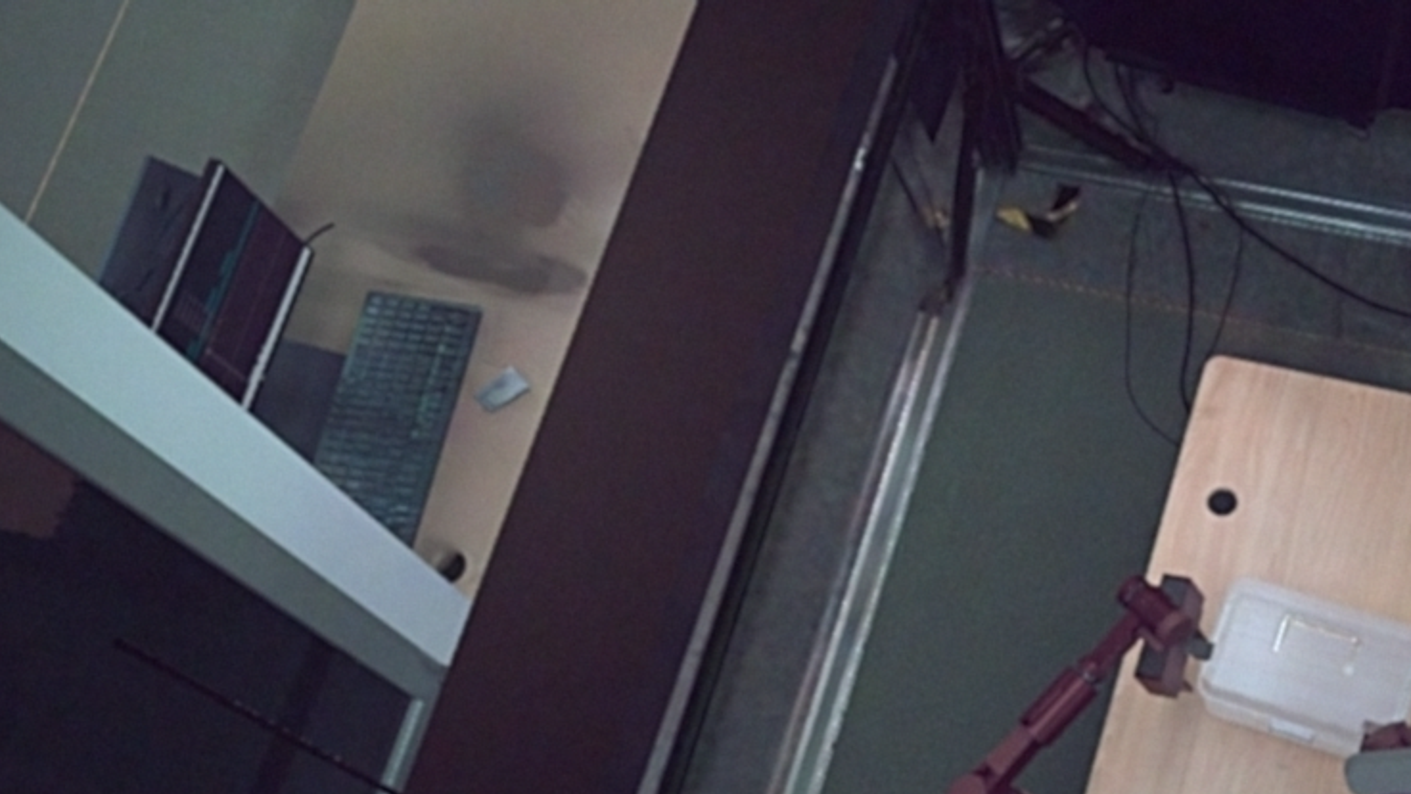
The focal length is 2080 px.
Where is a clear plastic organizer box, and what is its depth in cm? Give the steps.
Position in the image: (1335, 687)
Edge pixels: (1290, 740), (1334, 602)
Apparent size = √((1334 − 1290)² + (740 − 602)²) = 145 px
Actual size ≈ 21.4 cm
Distance = focal length × actual size ÷ apparent size = 2080 × 21.4 ÷ 145 = 307.0 cm
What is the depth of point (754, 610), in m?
4.031
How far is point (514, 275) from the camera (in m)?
3.480
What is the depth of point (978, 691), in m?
3.923
